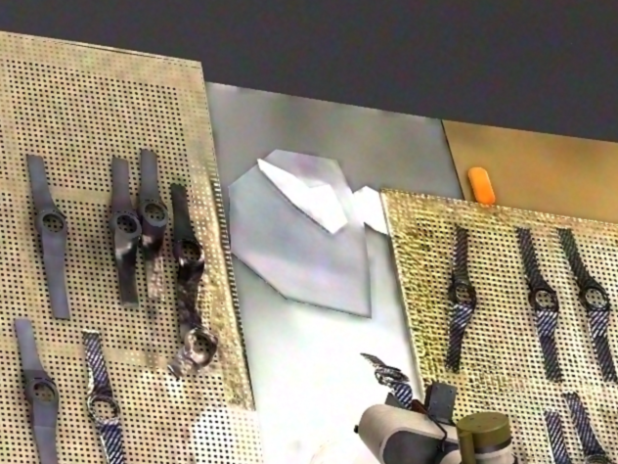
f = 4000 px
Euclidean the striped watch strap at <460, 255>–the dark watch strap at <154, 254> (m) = 0.39
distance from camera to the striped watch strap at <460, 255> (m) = 4.50
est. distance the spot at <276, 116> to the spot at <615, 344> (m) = 0.46
